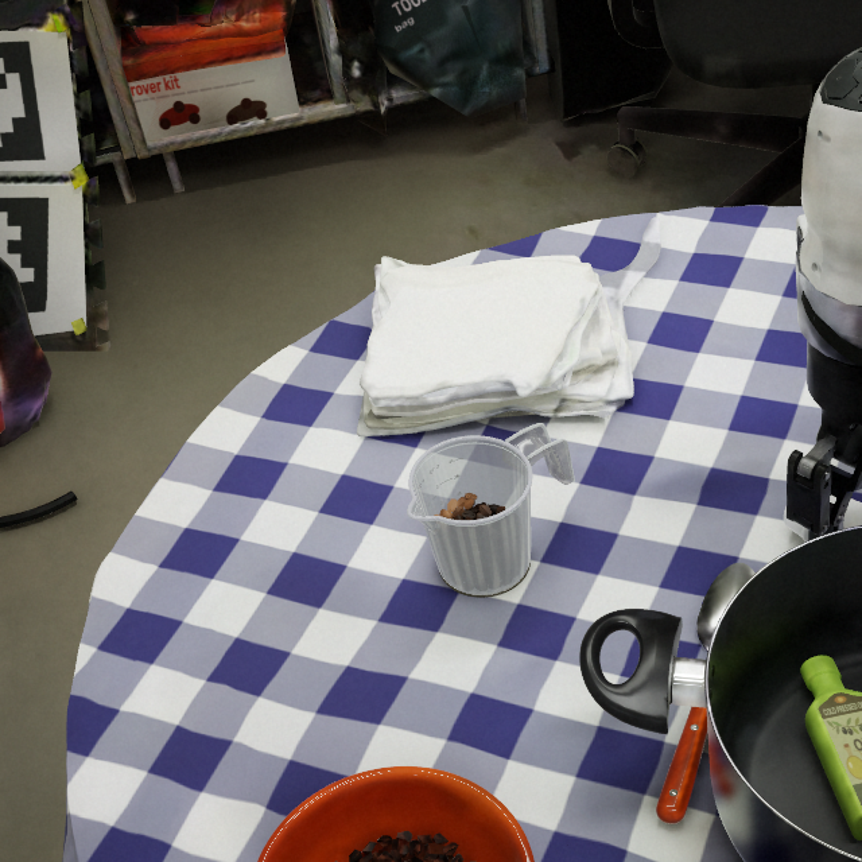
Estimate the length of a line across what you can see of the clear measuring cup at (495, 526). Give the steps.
True size ≈ 10.9 cm
Edge pixels: (480, 436), (507, 592)
Apparent size = √((507 - 480)² + (592 - 436)²) = 158 px
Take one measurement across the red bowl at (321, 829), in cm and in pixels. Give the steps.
True size ≈ 13.0 cm
Edge pixels: (289, 814), (511, 814)
Apparent size = 511 - 289 = 222 px
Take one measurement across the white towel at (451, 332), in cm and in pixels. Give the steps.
True size ≈ 16.8 cm
Edge pixels: (373, 331), (581, 335)
Apparent size = √((581 - 373)² + (335 - 331)²) = 208 px
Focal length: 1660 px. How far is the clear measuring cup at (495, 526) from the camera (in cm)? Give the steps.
Depth = focal length · true size / apparent size = 1660 · 10.9 / 158 = 114.5 cm
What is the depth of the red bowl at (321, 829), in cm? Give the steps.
Depth = focal length · true size / apparent size = 1660 · 13.0 / 222 = 97.2 cm
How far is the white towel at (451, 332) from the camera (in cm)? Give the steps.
Depth = focal length · true size / apparent size = 1660 · 16.8 / 208 = 134.1 cm
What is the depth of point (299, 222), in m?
2.74
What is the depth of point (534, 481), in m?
1.23
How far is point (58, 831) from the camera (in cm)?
194.3
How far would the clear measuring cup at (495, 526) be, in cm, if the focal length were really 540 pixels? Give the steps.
Depth = focal length · true size / apparent size = 540 · 10.9 / 158 = 37.3 cm
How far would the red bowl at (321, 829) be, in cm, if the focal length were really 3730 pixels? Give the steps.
Depth = focal length · true size / apparent size = 3730 · 13.0 / 222 = 218.4 cm
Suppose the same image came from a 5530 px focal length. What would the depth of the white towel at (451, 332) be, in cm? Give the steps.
Depth = focal length · true size / apparent size = 5530 · 16.8 / 208 = 446.7 cm
